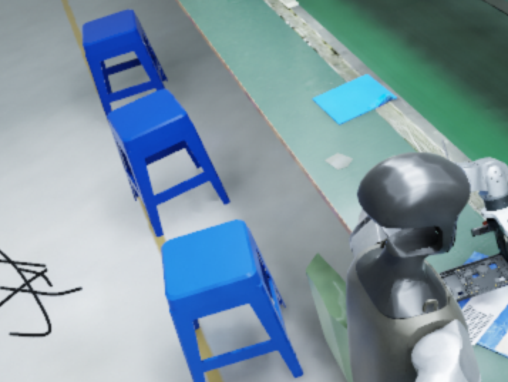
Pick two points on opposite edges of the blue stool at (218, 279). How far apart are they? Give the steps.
Real span ≈ 41.7 cm
Endpoints: (203, 229), (243, 360)
Span in pixels = sqrt((243 - 203)^2 + (360 - 229)^2) = 137 px
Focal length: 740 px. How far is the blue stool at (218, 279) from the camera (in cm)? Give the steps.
Distance from the camera = focal length * real span / span in pixels = 740 * 41.7 / 137 = 225.2 cm
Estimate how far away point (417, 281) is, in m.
1.019
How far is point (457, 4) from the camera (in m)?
2.338
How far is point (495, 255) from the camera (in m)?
1.452
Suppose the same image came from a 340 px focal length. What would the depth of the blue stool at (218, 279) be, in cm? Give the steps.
Distance from the camera = focal length * real span / span in pixels = 340 * 41.7 / 137 = 103.5 cm
